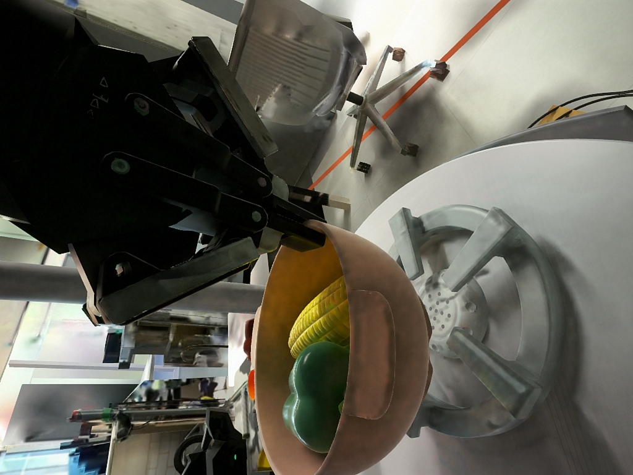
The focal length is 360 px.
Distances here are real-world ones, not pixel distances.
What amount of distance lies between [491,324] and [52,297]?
0.276 meters

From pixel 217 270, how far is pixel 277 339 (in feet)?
0.339

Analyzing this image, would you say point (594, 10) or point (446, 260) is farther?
point (594, 10)

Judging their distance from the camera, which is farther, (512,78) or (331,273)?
(512,78)

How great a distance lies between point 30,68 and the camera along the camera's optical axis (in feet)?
0.315

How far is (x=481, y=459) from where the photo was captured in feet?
0.611

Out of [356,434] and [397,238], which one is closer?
[356,434]

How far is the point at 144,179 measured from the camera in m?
0.128

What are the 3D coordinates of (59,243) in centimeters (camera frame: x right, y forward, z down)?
(-8.9, 12.3, 0.2)

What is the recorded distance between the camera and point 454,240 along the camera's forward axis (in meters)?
0.225

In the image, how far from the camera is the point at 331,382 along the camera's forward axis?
151 mm

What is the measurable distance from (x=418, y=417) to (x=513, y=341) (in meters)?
0.069

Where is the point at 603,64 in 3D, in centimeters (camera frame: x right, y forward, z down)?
(80.0, 99.8, -48.4)

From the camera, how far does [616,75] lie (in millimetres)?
963

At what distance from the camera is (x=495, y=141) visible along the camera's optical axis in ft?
1.072

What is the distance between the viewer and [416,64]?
69.32 inches

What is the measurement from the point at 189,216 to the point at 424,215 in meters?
0.153
